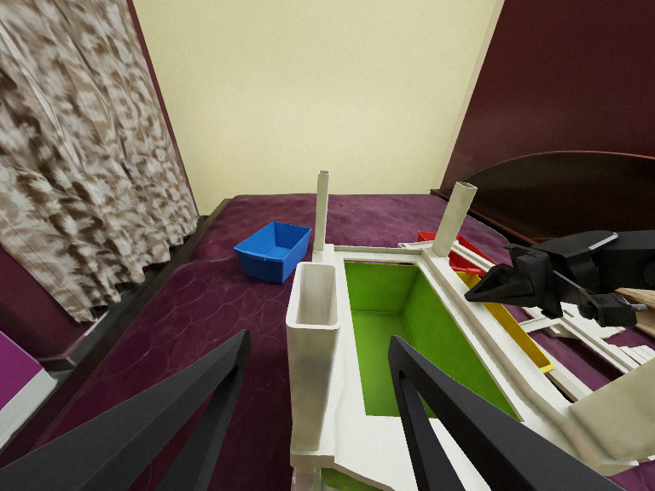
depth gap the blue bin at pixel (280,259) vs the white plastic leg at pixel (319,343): 28.3 inches
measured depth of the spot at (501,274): 12.5 inches
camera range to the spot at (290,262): 35.5 inches
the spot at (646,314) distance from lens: 30.7 inches
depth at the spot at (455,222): 15.0 inches
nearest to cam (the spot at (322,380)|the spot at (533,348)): the spot at (322,380)
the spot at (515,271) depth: 11.8 inches
